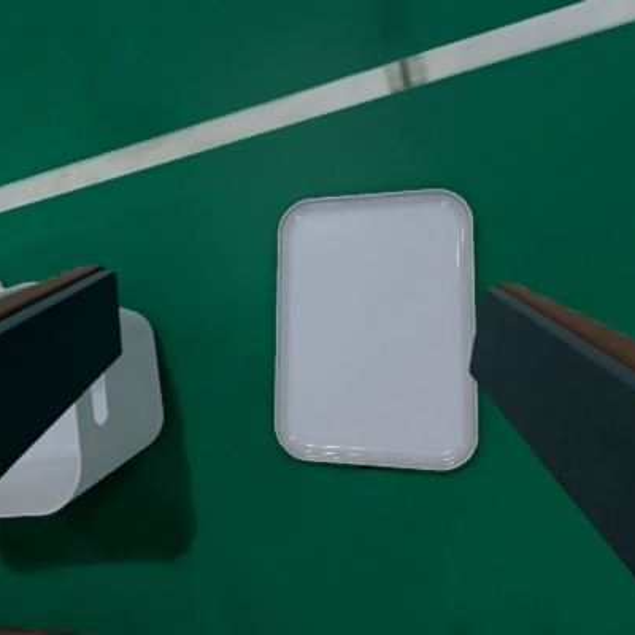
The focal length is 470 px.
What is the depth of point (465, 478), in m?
0.54
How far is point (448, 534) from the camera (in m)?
0.54
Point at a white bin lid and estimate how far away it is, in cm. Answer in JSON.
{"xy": [380, 370], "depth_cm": 57.7}
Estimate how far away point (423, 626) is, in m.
0.54
